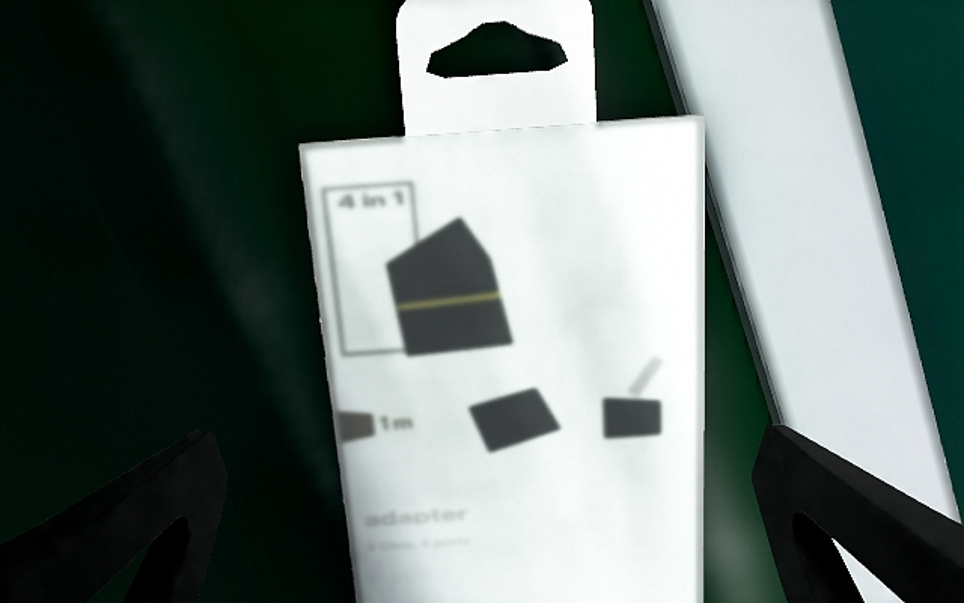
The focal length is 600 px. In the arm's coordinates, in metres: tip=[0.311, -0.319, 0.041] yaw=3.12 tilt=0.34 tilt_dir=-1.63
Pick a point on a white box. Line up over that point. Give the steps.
White box: at (499, 250)
Going straight down, the gripper lands at: (485, 380)
Error right in the picture ~ 0.004 m
Error up in the picture ~ 0.032 m
Picture right, in the arm's axes = (cos(yaw), sin(yaw)) = (cos(3.12), sin(3.12)) = (-1.000, 0.022)
Picture up, in the arm's axes = (-sin(yaw), cos(yaw)) = (-0.022, -1.000)
Move = error right * picture right + error up * picture up = 0.004 * (-1.000, 0.022) + 0.032 * (-0.022, -1.000) = (-0.005, -0.032) m
New position = tip + move = (0.311, -0.319) + (-0.005, -0.032) = (0.306, -0.351) m
Length of the move = sqrt((-0.005)**2 + (-0.032)**2) = 0.032 m
Already lined up (within 0.02 m)? 0.032 >= 0.02, so no
